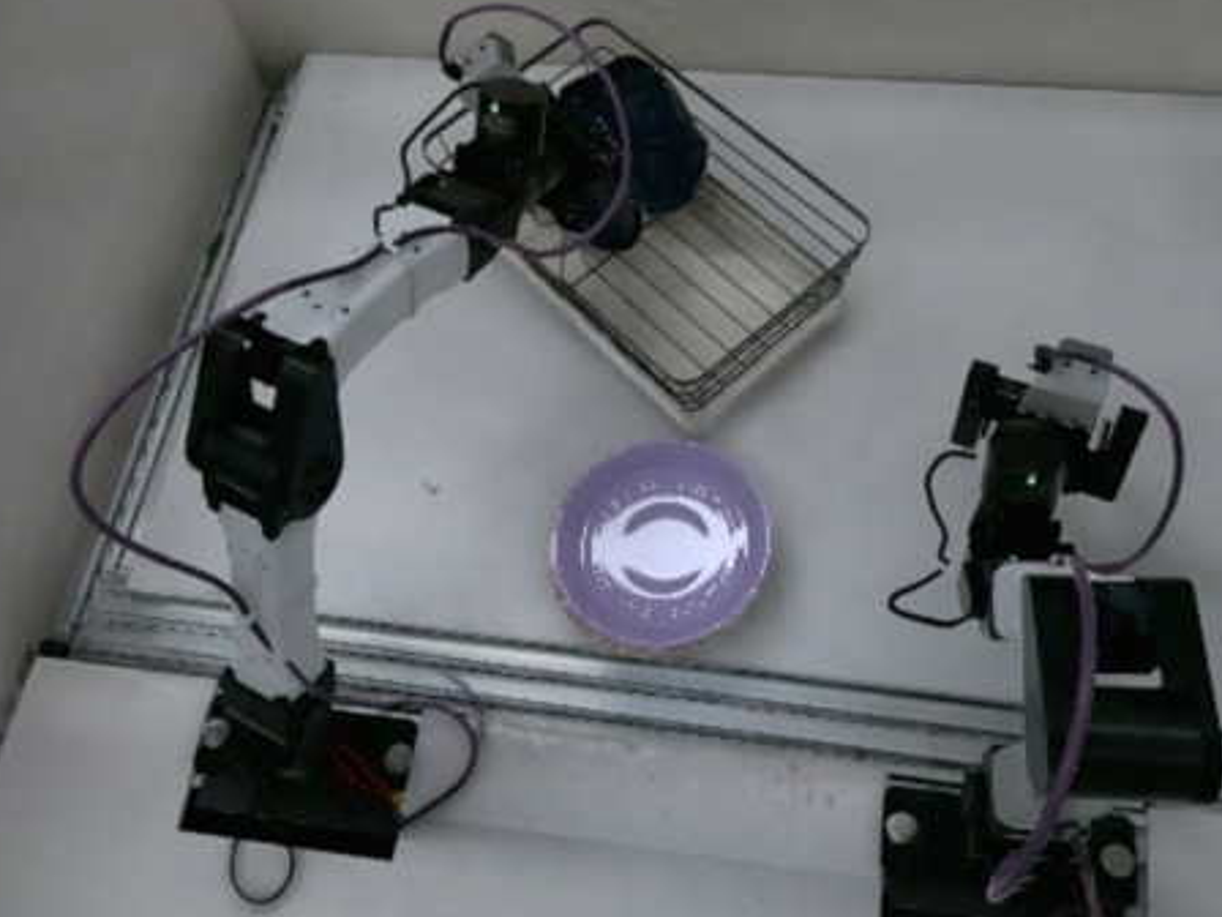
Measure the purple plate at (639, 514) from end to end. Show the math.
Actual span ≈ 20.0 cm
Edge pixels: (554, 544), (771, 544)
Span in the image = 771 − 554 = 217 px
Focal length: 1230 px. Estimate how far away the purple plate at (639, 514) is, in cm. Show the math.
Depth = focal length × actual span ÷ span in the image = 1230 × 20.0 ÷ 217 = 113.4 cm
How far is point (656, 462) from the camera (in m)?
1.172
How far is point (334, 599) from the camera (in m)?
1.190
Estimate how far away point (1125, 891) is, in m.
0.989
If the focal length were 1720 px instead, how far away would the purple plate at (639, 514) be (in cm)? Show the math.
Depth = focal length × actual span ÷ span in the image = 1720 × 20.0 ÷ 217 = 158.5 cm
